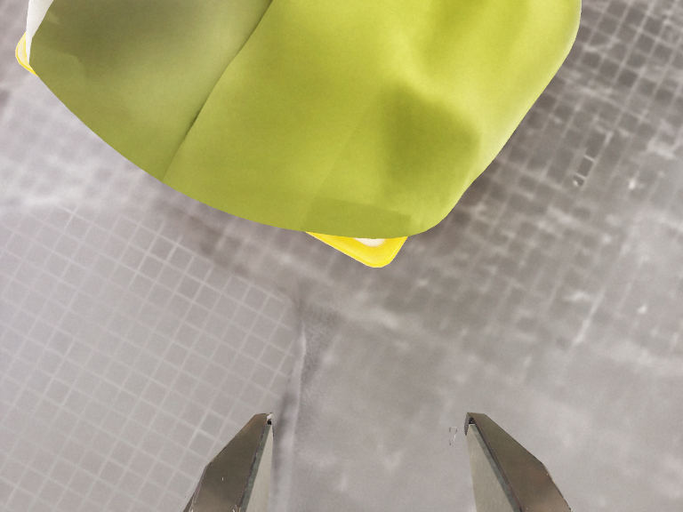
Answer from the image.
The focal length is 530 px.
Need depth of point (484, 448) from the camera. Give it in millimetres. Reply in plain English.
From where the picture was taken, point (484, 448) is about 97 millimetres away.
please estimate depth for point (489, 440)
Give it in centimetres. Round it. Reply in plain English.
Relative to the camera, point (489, 440) sits at a depth of 10 centimetres.
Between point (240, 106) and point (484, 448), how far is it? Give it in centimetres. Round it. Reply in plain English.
Measured in 3D, the distance from point (484, 448) to point (240, 106) is 13 centimetres.
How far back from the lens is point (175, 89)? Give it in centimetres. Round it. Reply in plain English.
The distance between the lens and point (175, 89) is 17 centimetres.
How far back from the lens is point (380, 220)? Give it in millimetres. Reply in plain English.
Along the camera's viewing axis, point (380, 220) is 179 millimetres out.
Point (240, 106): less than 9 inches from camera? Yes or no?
yes
